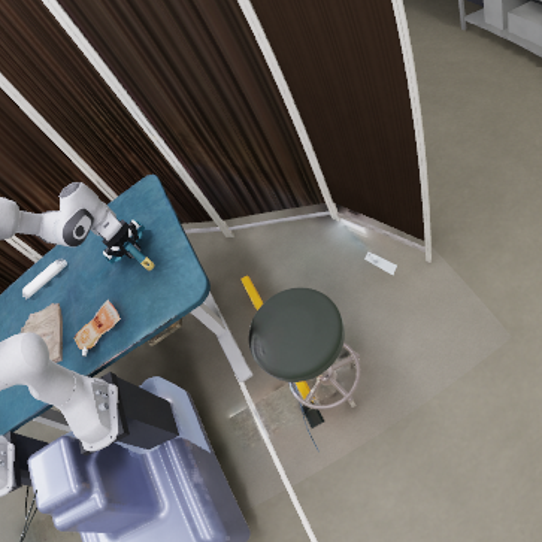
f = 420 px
the orange pouch seen at (x=96, y=329) range from camera: 4.1 ft
distance between the round stool seen at (x=282, y=348) and pixel (x=91, y=494): 2.4 ft
measured depth of the round stool seen at (x=282, y=348): 4.1 ft
proximity winner pixel (x=391, y=79) vs pixel (x=369, y=112): pixel (x=391, y=79)
